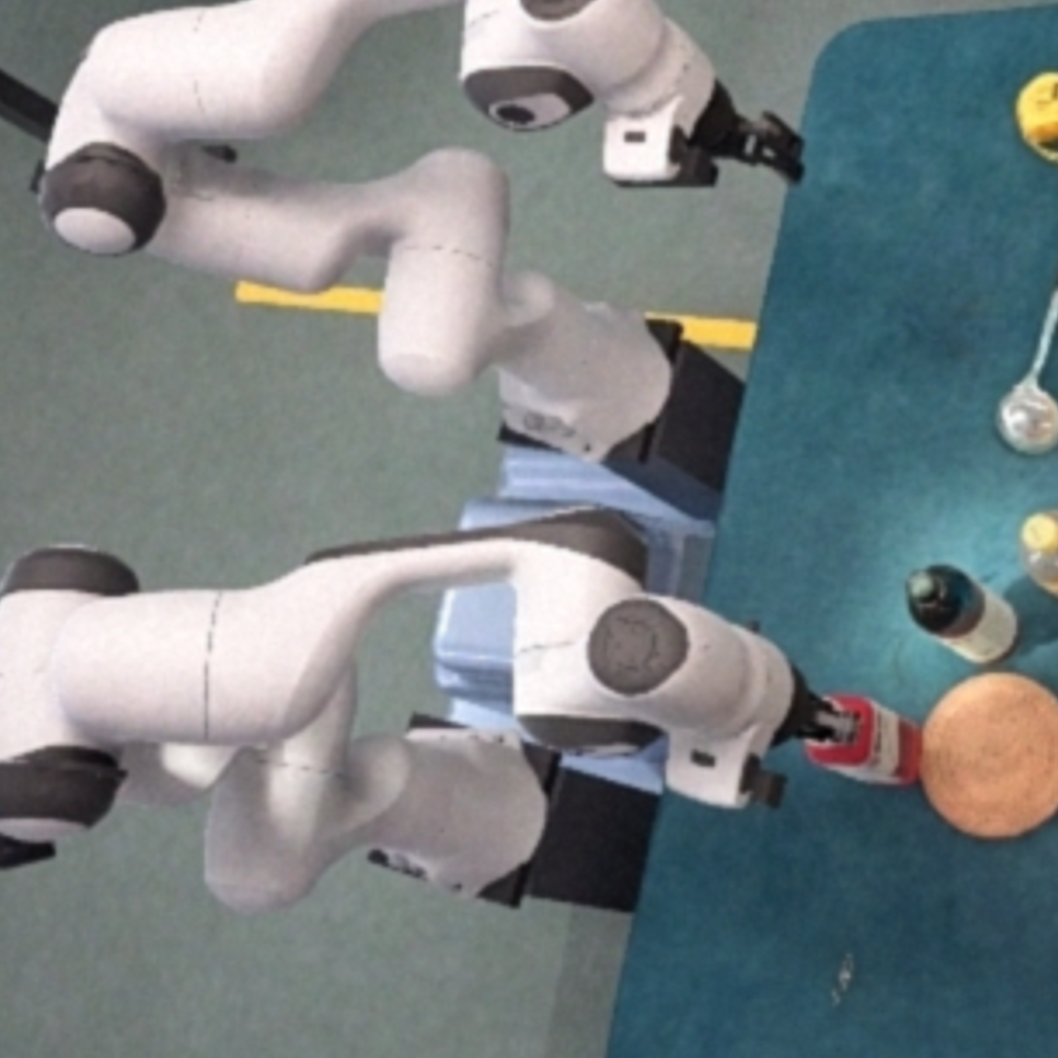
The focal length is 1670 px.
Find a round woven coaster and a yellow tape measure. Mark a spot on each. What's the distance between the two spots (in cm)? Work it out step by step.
Round woven coaster: pixel (1011, 719), depth ~ 159.6 cm
Yellow tape measure: pixel (1056, 102), depth ~ 176.8 cm
Difference in the image plane ~ 62.5 cm
Depth difference = 176.8 - 159.6 = 17.2 cm
Total distance = sqrt(difference in the image plane**2 + depth difference**2) = sqrt(62.5**2 + 17.2**2) = 64.8 cm
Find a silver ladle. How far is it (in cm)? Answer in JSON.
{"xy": [1021, 424], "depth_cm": 166.3}
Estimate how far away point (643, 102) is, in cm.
137.8
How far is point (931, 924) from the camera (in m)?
1.573
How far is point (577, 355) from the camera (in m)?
1.781
